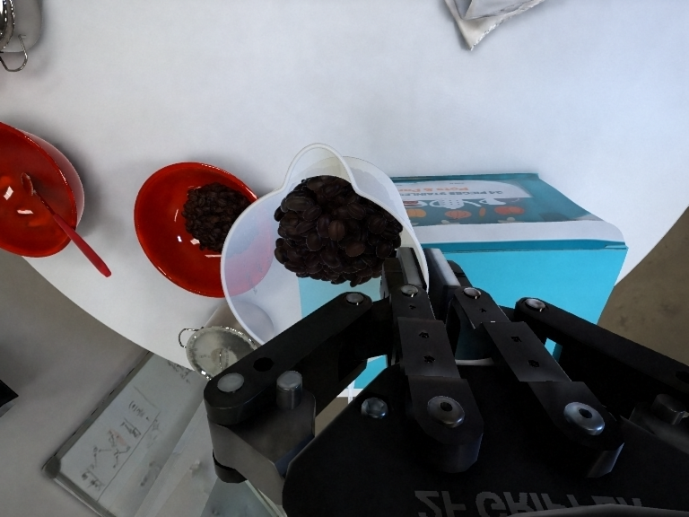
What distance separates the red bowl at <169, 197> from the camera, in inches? Depth: 17.8 inches.
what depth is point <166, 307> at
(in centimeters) Depth: 55.7 centimeters.
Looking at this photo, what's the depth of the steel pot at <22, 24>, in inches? It's roughly 15.1 inches from the lens.
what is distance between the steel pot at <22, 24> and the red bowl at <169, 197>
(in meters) Roughly 0.209 meters.
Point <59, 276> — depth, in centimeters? I'd say 55.5 centimeters.
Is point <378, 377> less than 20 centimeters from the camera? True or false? true
